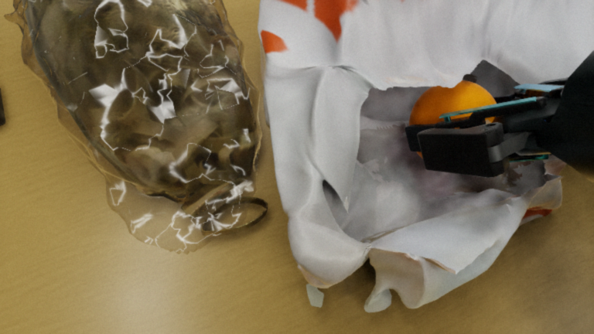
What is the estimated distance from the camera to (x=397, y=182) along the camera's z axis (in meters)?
0.337

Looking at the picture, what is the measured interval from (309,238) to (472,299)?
188 millimetres

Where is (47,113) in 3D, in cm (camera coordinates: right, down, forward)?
(-23.3, -5.0, 33.2)

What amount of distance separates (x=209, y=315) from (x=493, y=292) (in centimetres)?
23.5

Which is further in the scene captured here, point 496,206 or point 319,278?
point 496,206

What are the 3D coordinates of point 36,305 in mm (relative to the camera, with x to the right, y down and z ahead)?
(-188, 100, 257)

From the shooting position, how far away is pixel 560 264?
0.323 meters

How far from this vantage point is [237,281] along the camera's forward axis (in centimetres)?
28.2

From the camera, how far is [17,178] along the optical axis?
299 mm

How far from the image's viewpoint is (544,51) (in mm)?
305

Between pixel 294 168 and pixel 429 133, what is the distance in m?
0.095

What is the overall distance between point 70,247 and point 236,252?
0.128 m

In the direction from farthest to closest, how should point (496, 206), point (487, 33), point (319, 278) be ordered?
1. point (487, 33)
2. point (496, 206)
3. point (319, 278)

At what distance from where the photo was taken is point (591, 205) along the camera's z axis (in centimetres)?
35.8

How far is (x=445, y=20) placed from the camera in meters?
0.280

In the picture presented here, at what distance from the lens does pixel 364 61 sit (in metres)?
0.232

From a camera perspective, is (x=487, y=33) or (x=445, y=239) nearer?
(x=445, y=239)
